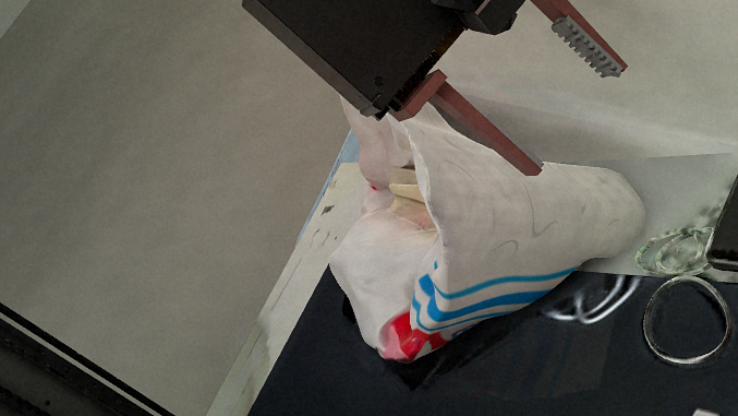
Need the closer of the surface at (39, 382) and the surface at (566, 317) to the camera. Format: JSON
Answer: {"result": "surface at (566, 317)"}
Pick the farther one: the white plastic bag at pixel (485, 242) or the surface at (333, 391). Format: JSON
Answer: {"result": "surface at (333, 391)"}
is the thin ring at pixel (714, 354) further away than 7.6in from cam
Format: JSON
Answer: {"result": true}
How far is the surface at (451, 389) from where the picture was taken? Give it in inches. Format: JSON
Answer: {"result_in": 22.8}
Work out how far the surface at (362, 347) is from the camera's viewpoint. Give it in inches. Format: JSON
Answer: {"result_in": 25.8}
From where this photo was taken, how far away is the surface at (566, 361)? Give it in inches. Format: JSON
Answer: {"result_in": 21.2}
